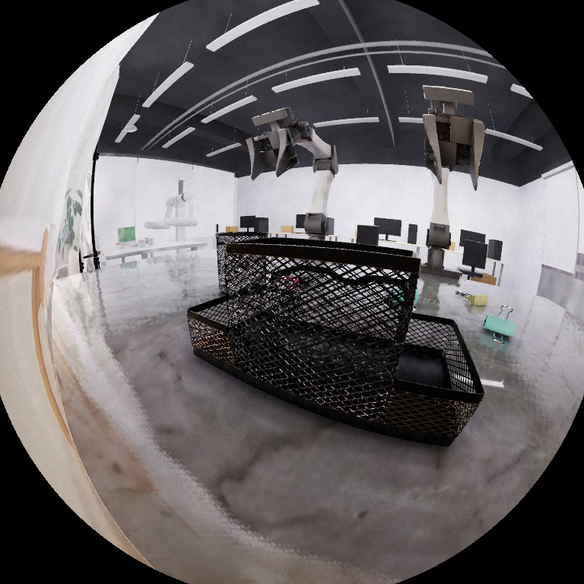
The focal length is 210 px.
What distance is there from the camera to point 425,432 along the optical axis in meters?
0.082

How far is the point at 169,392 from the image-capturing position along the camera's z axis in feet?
0.394

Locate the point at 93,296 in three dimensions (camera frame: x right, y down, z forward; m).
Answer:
(-0.394, 0.008, 0.293)

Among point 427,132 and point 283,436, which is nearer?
point 283,436

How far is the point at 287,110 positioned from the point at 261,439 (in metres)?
0.658

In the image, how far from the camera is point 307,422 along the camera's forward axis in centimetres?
10.9

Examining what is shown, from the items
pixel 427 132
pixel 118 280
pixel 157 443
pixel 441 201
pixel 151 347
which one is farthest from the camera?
pixel 441 201

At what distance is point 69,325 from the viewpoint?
17.6 cm

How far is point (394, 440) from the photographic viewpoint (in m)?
0.090

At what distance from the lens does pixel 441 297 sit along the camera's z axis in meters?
0.351

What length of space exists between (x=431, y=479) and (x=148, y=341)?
0.251 meters

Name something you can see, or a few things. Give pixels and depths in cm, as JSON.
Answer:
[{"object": "teal binder clip", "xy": [500, 325], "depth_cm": 19.0}, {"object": "black mesh desk organizer", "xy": [407, 378], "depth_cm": 13.8}]

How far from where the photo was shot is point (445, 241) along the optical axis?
0.527m

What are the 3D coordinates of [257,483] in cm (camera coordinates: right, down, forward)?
(-1.6, 8.8, 6.9)

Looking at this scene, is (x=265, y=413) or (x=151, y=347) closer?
(x=265, y=413)

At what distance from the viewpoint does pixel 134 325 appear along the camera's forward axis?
208mm

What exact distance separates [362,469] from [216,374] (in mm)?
120

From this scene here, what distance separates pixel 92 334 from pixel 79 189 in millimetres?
1004
